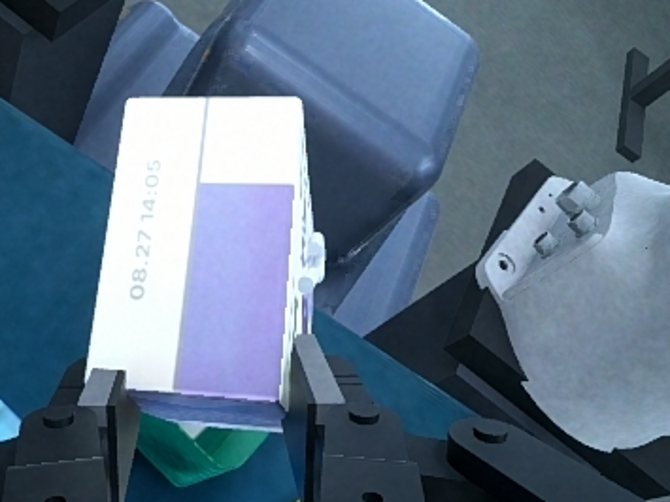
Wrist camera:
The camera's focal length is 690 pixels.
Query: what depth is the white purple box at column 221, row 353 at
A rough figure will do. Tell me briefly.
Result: It's roughly 0.13 meters from the lens.
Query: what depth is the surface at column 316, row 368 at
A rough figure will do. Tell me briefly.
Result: It's roughly 0.13 meters from the lens.
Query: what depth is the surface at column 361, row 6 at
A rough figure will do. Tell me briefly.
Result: It's roughly 0.59 meters from the lens.
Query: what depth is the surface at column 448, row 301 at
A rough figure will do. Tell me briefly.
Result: It's roughly 0.58 meters from the lens.
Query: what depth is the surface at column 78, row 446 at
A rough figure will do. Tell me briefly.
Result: It's roughly 0.10 meters from the lens.
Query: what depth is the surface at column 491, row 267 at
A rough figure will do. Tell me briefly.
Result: It's roughly 0.50 meters from the lens.
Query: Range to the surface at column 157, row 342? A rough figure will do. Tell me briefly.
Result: Roughly 0.13 meters from the viewpoint.
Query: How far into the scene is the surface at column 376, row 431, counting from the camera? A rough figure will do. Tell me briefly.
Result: Looks like 0.11 meters.
